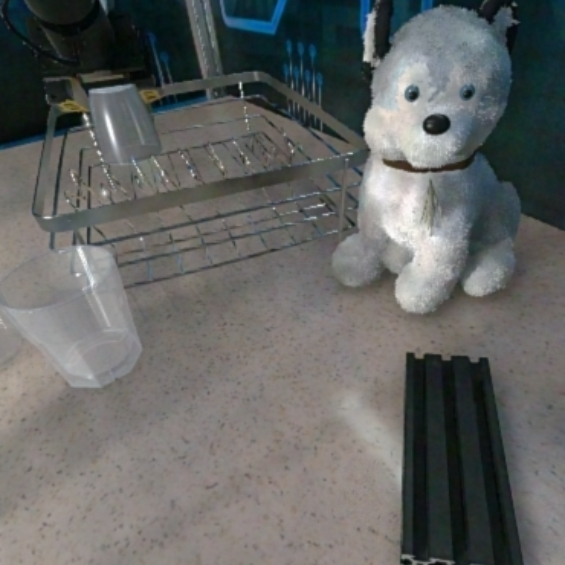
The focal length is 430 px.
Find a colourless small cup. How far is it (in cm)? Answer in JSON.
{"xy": [98, 333], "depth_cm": 32.2}
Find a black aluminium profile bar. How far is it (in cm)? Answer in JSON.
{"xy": [448, 454], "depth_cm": 26.5}
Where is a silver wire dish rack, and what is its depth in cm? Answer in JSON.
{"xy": [332, 165], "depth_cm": 39.5}
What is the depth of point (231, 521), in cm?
26.3
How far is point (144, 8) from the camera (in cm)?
91.6
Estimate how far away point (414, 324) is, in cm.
38.4
